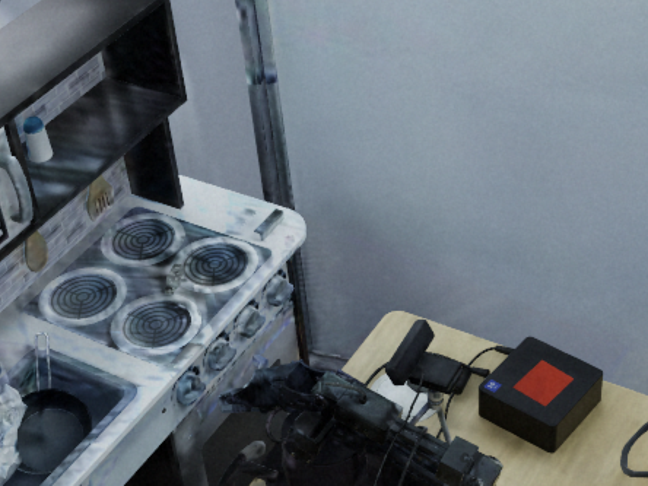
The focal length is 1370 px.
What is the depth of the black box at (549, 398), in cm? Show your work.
True span ≈ 12.4 cm
Opposite edges: (494, 369), (585, 417)
Span in pixels = √((585 - 494)² + (417 - 369)²) = 103 px
Distance from the camera = focal length · true span / span in pixels = 1370 · 12.4 / 103 = 164.9 cm
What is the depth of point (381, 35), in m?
2.15
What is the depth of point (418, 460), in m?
1.54
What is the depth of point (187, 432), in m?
1.81
